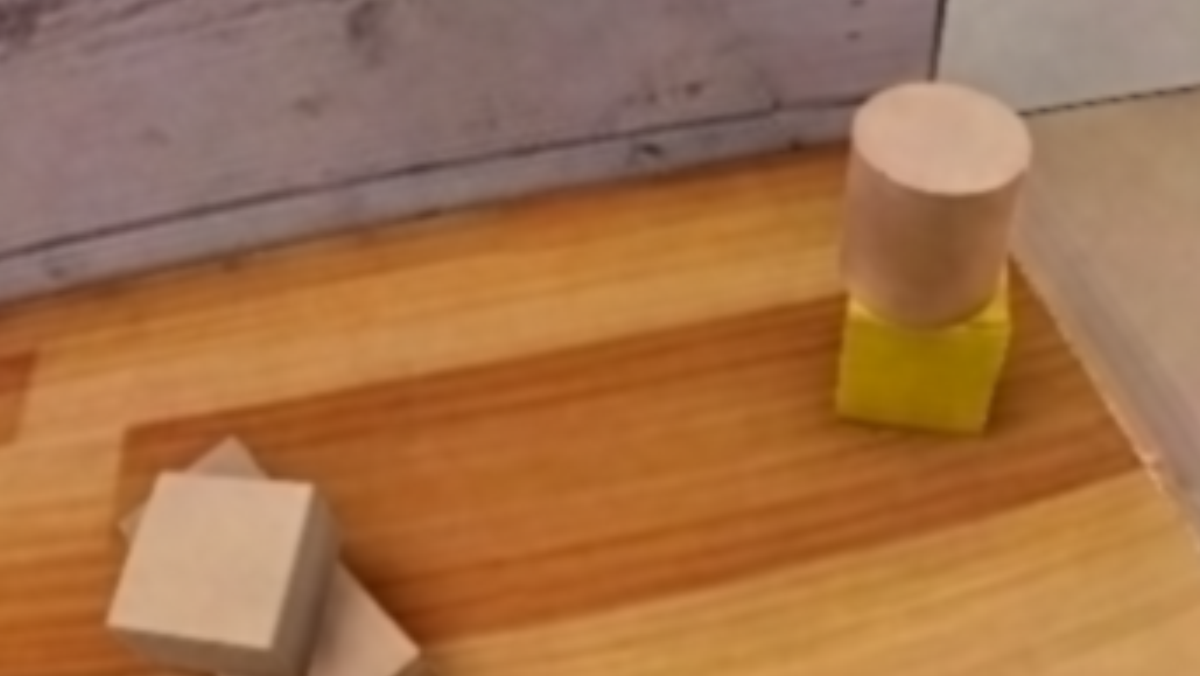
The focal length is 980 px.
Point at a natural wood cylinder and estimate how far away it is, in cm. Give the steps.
Position in the image: (911, 145)
Edges: (898, 325), (955, 84)
Size in the image = sqrt((955 - 898)^2 + (325 - 84)^2) = 248 px
Real size: about 4.0 cm
Distance = focal length * real size / size in the image = 980 * 4.0 / 248 = 15.8 cm
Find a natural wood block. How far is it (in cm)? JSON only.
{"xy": [225, 586], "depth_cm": 12.2}
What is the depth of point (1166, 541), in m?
0.16
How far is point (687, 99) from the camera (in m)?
0.22
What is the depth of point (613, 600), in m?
0.15
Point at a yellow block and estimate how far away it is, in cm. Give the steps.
Position in the image: (893, 373)
Edges: (843, 333), (1003, 351)
Size in the image = sqrt((1003 - 843)^2 + (351 - 333)^2) = 161 px
Real size: about 2.7 cm
Distance = focal length * real size / size in the image = 980 * 2.7 / 161 = 16.4 cm
